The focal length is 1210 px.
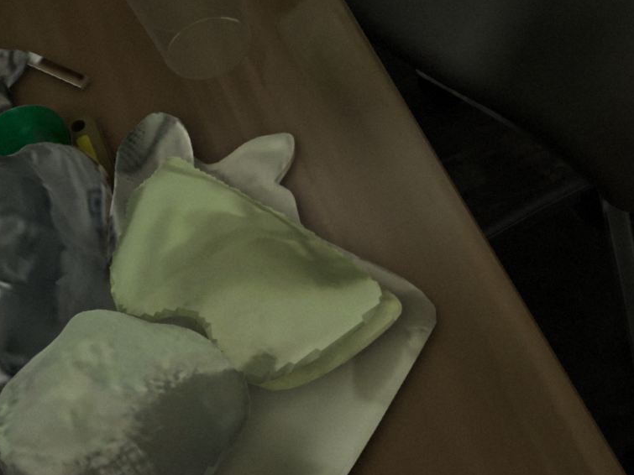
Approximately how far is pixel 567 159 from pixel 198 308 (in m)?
0.41

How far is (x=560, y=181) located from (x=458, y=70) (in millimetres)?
474

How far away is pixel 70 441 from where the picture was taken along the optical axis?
60.2 cm

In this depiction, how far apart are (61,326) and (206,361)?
106 millimetres

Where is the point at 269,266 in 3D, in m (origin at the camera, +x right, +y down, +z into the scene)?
(-0.027, 0.016, 0.682)

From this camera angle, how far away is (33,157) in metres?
0.74

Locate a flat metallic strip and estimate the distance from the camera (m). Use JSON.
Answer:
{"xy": [79, 78], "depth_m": 0.869}

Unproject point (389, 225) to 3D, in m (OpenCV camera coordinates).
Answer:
(0.045, -0.008, 0.753)

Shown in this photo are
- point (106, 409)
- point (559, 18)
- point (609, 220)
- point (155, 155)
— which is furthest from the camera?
point (609, 220)

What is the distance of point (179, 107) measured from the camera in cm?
84.1

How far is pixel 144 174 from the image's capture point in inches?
31.05

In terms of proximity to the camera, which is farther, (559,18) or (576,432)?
(559,18)

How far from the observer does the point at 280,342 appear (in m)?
0.66

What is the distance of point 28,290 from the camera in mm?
693

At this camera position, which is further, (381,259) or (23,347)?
(381,259)

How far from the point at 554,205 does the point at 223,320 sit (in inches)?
33.40

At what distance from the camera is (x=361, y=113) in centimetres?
80.8

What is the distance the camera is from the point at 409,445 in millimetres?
668
